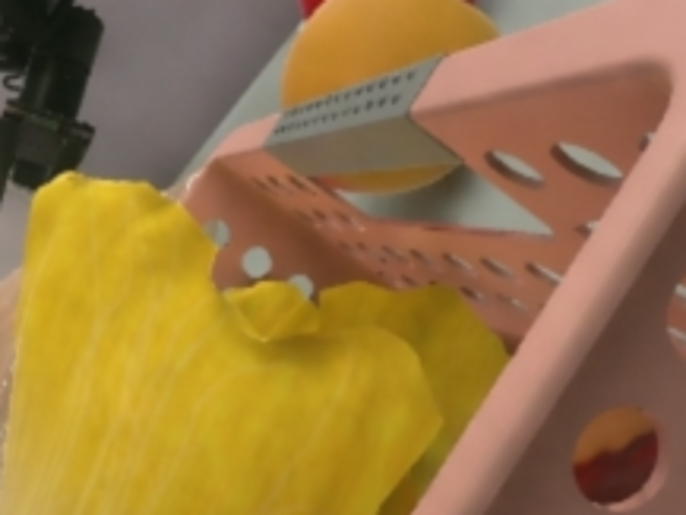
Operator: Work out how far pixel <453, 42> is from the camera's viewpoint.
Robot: around 31.2 cm
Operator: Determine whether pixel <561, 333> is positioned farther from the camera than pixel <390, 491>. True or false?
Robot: false
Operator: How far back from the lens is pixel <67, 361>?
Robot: around 21.4 cm
